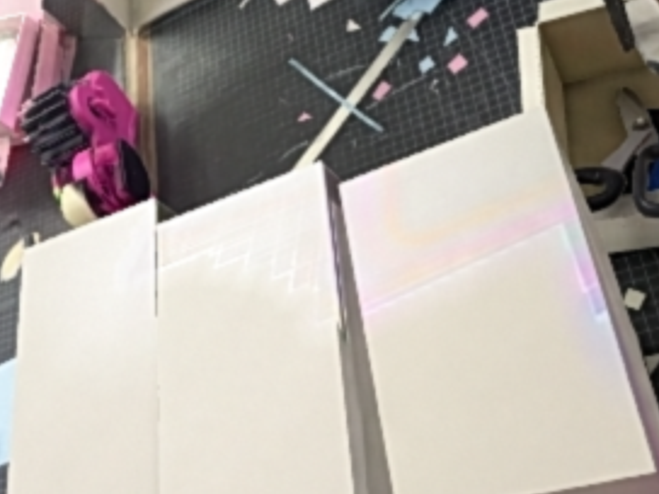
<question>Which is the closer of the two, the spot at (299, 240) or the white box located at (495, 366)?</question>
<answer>the white box located at (495, 366)</answer>
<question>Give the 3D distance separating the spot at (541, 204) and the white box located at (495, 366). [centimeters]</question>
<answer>7.2 centimetres</answer>
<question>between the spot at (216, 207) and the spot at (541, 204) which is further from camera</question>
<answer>the spot at (216, 207)</answer>
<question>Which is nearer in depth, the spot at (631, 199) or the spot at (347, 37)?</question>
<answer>the spot at (631, 199)</answer>
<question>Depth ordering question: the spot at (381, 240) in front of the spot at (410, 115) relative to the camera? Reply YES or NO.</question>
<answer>YES</answer>
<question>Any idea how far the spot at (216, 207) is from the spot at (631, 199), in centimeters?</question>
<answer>29.6 centimetres</answer>
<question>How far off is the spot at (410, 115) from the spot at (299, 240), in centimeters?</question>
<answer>42.4 centimetres</answer>
